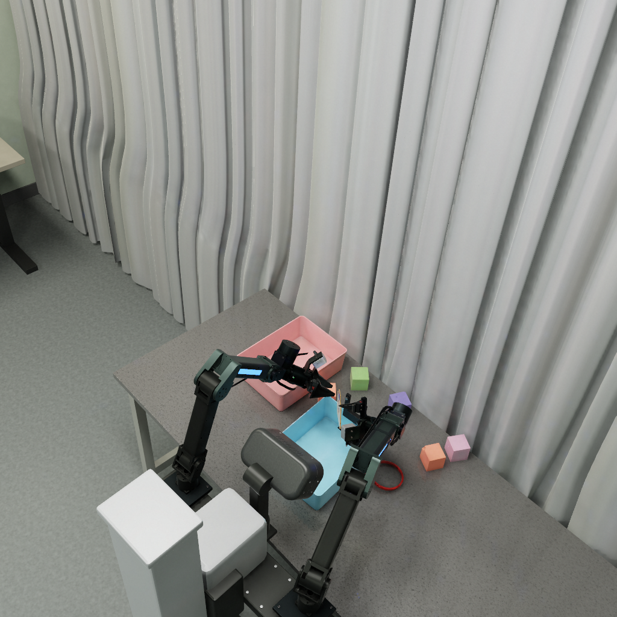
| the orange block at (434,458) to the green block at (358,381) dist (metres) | 0.4 |
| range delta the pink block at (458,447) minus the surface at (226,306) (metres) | -1.0 |
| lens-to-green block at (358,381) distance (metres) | 2.6 |
